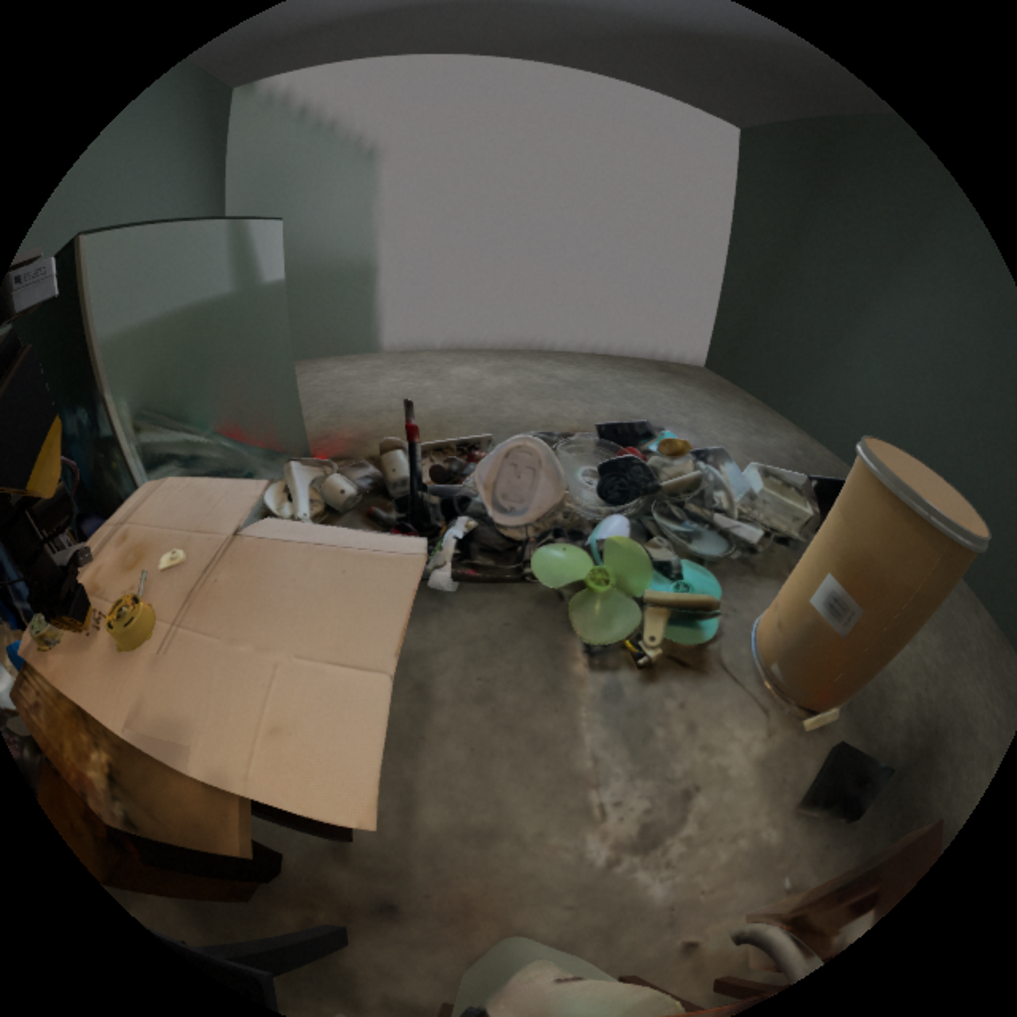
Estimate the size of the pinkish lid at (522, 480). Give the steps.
True span ≈ 27.5 cm
Endpoints: (486, 505), (557, 457)
Span in pixels = √((557 − 486)² + (505 − 457)²) = 86 px
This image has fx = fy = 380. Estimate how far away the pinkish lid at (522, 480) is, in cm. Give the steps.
Distance = focal length × true span / span in pixels = 380 × 27.5 / 86 = 121.5 cm
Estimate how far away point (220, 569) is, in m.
0.443
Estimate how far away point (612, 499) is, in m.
1.281
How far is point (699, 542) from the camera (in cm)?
120.7
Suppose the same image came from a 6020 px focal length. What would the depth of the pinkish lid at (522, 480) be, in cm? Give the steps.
Distance = focal length × true span / span in pixels = 6020 × 27.5 / 86 = 1925.0 cm
